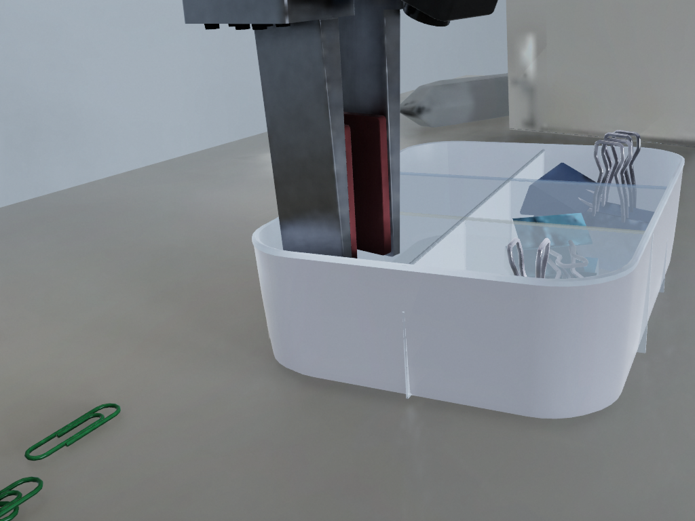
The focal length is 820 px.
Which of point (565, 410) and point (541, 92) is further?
point (541, 92)

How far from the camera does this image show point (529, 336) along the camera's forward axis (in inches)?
7.90

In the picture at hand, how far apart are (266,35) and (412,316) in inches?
3.31

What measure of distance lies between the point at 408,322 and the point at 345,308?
0.019m

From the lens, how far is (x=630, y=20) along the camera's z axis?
48.8 centimetres

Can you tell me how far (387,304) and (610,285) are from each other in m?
0.057

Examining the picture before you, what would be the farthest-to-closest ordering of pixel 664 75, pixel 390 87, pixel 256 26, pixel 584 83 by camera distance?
pixel 584 83 > pixel 664 75 > pixel 390 87 > pixel 256 26

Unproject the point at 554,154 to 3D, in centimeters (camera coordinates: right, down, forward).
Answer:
(8.4, -4.3, 33.1)

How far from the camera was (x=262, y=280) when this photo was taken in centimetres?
23.8

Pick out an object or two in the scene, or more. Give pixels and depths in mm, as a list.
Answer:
- blue binder clips (607,140): 284 mm

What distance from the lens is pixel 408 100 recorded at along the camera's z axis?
1.924ft

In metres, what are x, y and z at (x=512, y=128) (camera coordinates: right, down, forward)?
(0.114, -0.092, 0.569)

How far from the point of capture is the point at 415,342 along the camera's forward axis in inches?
8.53

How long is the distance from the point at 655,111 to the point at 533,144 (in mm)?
198

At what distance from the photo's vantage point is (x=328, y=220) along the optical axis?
0.226m

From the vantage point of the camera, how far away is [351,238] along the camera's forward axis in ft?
0.755

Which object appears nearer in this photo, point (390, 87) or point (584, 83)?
point (390, 87)

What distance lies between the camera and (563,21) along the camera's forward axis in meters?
0.519
